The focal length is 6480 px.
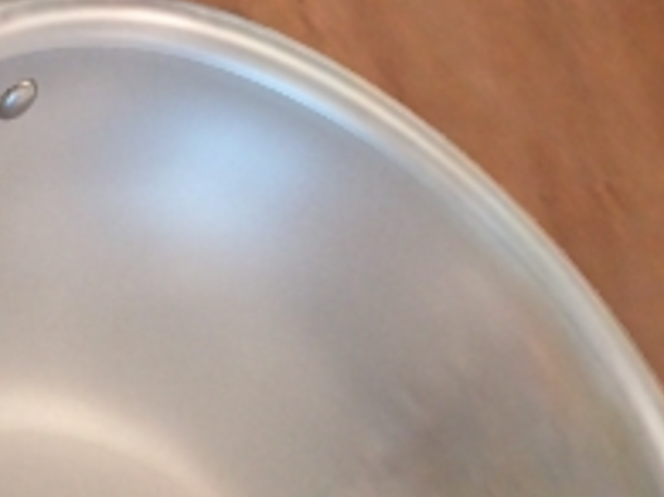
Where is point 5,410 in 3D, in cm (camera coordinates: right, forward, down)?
(-2.8, 55.4, 1.4)

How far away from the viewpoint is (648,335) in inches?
24.28

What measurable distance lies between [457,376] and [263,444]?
0.02 metres

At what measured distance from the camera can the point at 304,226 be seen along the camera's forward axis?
567 millimetres

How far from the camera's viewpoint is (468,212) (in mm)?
566

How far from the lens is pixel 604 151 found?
0.63 m

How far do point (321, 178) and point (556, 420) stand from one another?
0.03m

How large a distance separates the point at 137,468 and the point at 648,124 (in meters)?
0.09

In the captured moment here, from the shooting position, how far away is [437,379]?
57.0 centimetres

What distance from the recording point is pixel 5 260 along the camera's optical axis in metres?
0.55

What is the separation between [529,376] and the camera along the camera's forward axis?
568mm

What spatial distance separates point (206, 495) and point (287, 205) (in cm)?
2.6

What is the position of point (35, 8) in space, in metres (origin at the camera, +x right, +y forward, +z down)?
(-0.025, 0.541, -0.020)

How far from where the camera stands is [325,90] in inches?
22.07

